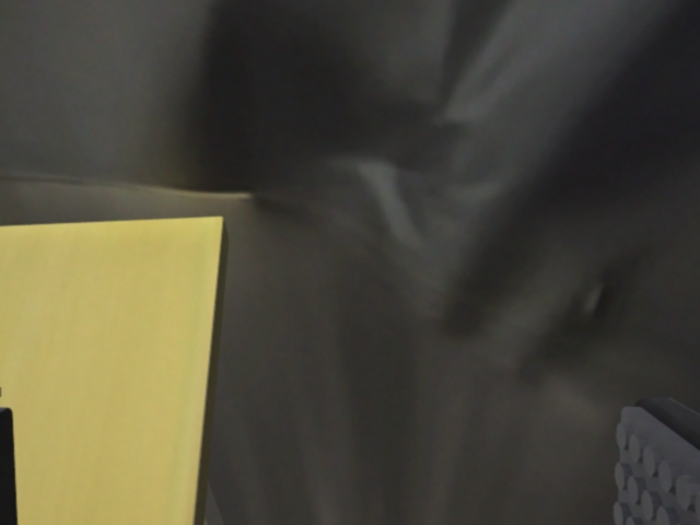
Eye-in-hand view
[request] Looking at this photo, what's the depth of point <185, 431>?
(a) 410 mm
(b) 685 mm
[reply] a
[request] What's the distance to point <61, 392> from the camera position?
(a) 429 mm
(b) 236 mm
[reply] a
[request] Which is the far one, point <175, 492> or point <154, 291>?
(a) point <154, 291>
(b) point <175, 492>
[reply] a
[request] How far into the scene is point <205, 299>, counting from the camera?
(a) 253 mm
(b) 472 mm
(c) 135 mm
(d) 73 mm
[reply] b
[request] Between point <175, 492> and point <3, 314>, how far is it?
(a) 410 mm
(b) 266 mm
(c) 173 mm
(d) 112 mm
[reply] c
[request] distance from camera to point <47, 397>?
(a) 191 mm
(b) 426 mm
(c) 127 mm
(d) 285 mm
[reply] b
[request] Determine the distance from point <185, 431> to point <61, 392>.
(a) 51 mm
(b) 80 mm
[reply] b
